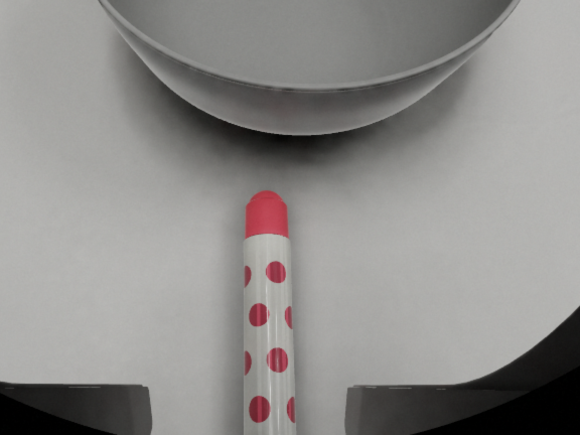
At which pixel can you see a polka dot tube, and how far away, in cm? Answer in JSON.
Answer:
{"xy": [278, 398], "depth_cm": 17.3}

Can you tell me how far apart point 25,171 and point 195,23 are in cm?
10.4

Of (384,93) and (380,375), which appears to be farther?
(380,375)

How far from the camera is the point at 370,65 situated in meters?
0.248

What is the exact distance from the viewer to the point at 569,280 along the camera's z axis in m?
0.215

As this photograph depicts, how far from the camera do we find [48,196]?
217 millimetres

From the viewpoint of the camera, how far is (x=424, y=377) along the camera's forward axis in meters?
0.196

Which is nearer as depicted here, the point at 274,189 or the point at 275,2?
the point at 274,189

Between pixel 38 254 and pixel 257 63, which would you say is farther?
pixel 257 63

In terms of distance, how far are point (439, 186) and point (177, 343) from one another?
0.125 metres

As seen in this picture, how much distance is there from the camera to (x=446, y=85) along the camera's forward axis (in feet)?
0.825

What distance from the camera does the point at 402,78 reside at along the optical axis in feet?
0.542

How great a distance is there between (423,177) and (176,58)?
118 mm

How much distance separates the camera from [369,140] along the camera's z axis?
0.777 feet

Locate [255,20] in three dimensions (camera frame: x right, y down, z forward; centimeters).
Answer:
(-1.7, -9.5, 25.5)

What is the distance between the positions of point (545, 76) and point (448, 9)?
0.057 meters

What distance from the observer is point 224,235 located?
215 millimetres

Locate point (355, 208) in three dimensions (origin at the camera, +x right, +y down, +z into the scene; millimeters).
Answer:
(27, -4, 223)
